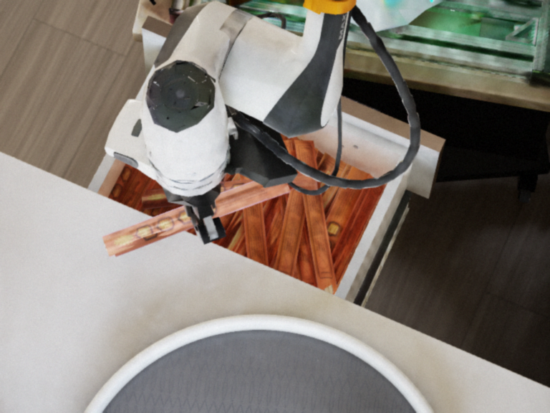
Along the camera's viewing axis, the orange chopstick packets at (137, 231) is 2.3 m out.
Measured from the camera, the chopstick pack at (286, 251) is 2.4 m away.
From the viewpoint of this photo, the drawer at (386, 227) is 2.5 m away.
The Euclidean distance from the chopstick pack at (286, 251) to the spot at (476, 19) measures 0.4 m.
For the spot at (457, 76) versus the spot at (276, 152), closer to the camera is the spot at (276, 152).
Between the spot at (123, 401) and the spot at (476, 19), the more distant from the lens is the spot at (476, 19).
